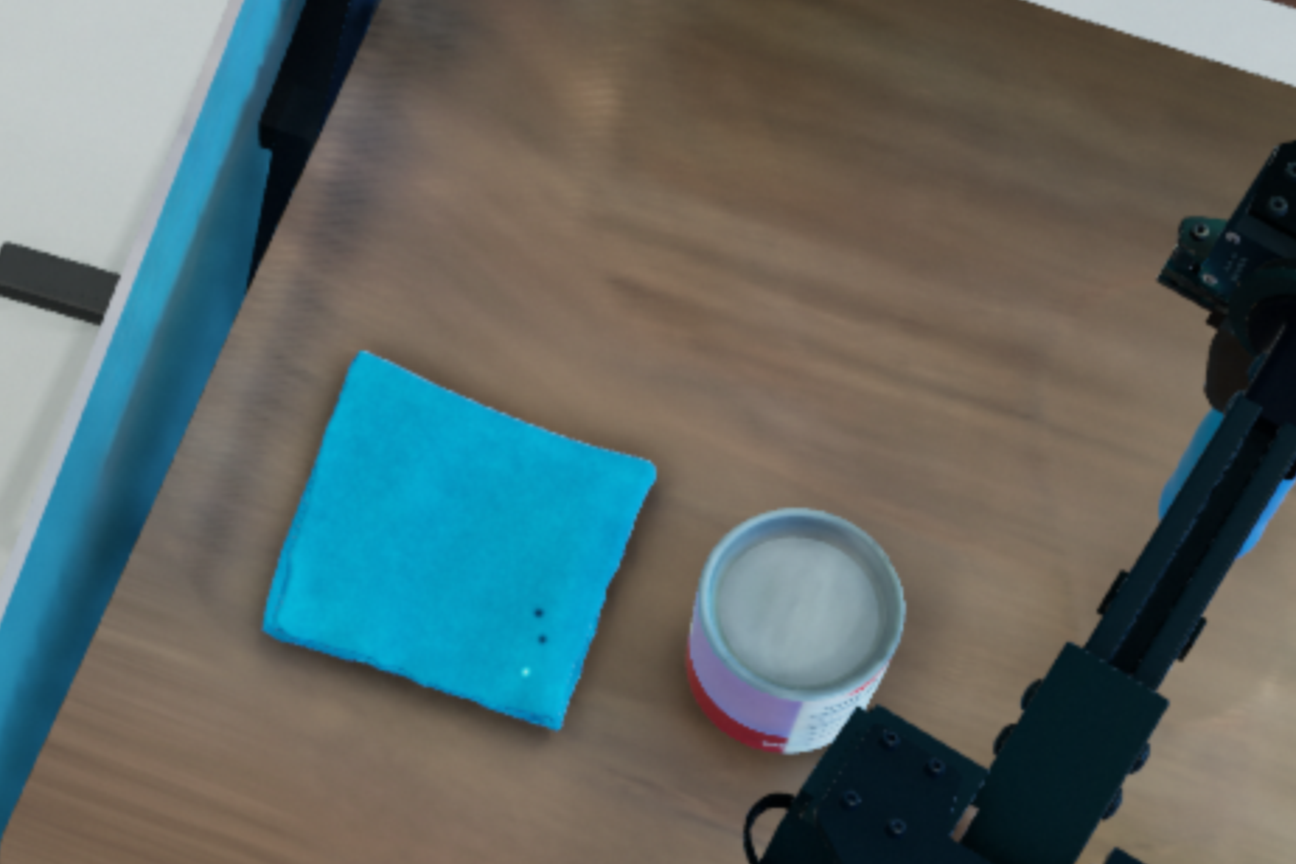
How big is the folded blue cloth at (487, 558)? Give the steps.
True size ≈ 10.8 cm
Opposite edges: (306, 489), (602, 602)
Size in the image = √((602 - 306)² + (602 - 489)²) = 317 px
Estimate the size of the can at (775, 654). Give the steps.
True size ≈ 8.1 cm
Opposite edges: (734, 737), (844, 519)
Size in the image = √((844 - 734)² + (737 - 519)²) = 244 px
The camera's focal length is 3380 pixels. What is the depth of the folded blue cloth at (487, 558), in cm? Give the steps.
Distance = focal length · true size / size in the image = 3380 · 10.8 / 317 = 115.2 cm
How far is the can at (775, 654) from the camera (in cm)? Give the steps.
Distance = focal length · true size / size in the image = 3380 · 8.1 / 244 = 112.2 cm
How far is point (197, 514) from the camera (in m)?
1.151
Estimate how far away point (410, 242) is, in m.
1.198
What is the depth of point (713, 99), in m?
1.225
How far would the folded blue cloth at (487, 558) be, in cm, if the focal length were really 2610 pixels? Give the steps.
Distance = focal length · true size / size in the image = 2610 · 10.8 / 317 = 88.9 cm
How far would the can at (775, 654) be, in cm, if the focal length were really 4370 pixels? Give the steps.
Distance = focal length · true size / size in the image = 4370 · 8.1 / 244 = 145.1 cm
